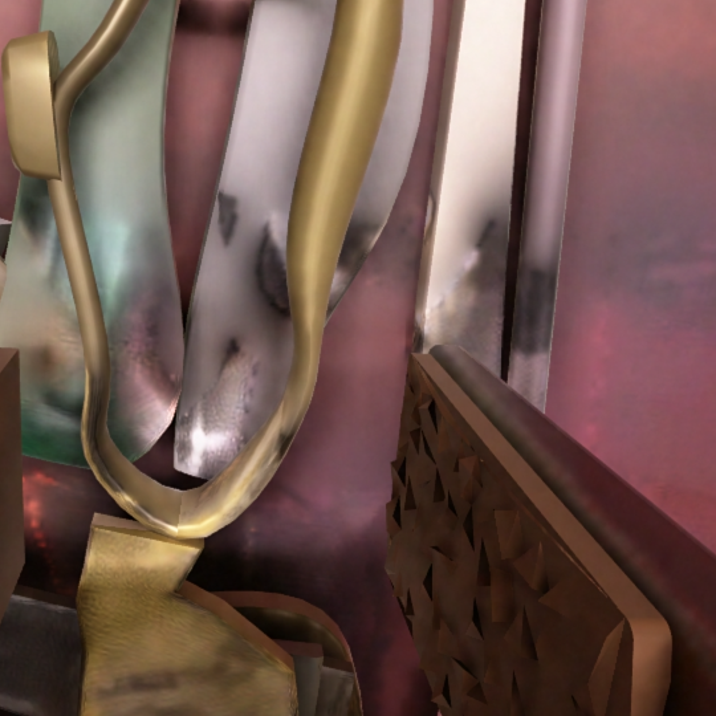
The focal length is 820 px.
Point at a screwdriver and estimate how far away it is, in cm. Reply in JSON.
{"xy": [542, 175], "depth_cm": 11.2}
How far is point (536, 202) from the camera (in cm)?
11.3
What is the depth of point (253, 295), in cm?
11.1
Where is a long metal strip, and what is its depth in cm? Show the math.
Position in the image: (464, 195)
Opposite edges: (432, 163), (513, 168)
Span in pixels = sqrt((513 - 432)^2 + (168 - 163)^2) = 81 px
Actual span ≈ 1.1 cm
Distance = focal length * actual span / span in pixels = 820 * 1.1 / 81 = 11.1 cm
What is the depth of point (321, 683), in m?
0.116
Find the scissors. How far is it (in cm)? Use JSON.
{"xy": [155, 663], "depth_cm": 10.6}
